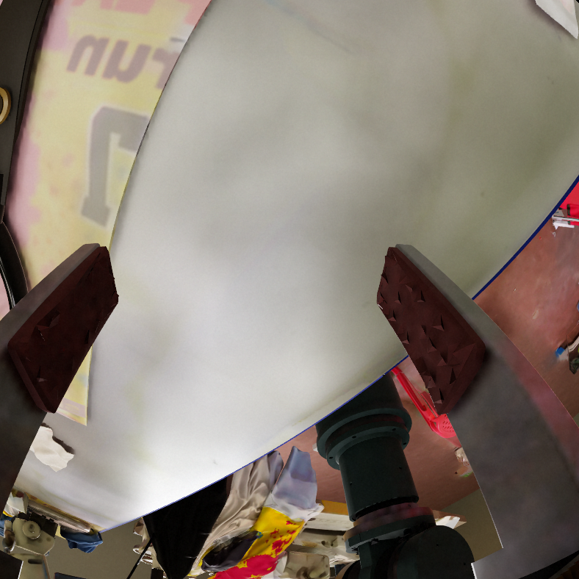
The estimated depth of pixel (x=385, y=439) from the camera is 15.1 in.
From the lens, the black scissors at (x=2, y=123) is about 2.8 in away.
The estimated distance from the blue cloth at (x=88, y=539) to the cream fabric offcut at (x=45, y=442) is 13.9 in.
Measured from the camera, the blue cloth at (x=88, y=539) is 12.6 in away.
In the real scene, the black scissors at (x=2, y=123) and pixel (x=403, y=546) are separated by 18.2 in, point to point.
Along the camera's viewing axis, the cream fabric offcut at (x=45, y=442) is 7.5 in out.
